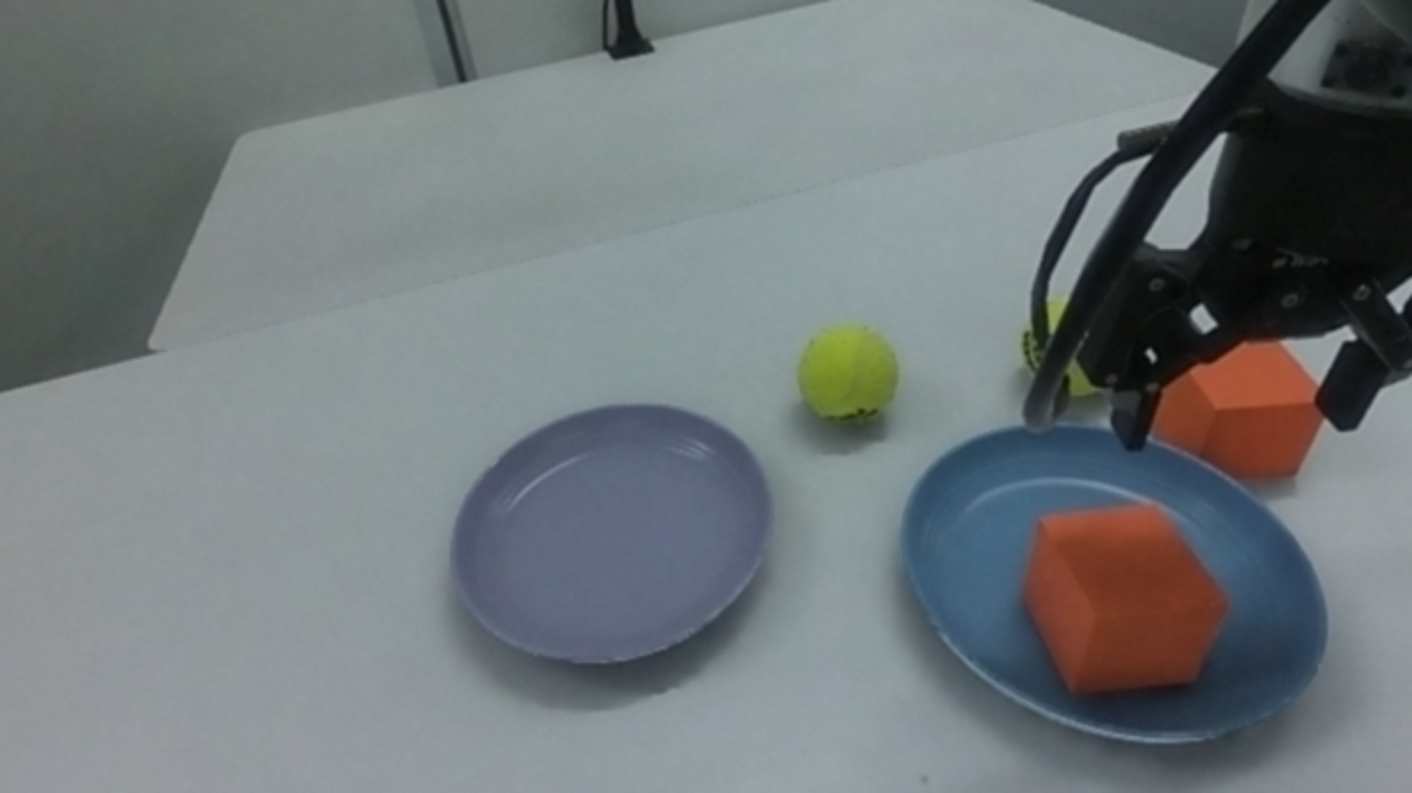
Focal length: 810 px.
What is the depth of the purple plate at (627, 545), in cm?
48.6
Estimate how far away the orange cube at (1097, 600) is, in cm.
38.4
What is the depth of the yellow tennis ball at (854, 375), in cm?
54.0
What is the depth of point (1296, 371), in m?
0.470
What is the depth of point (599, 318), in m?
0.711
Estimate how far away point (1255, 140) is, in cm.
27.8
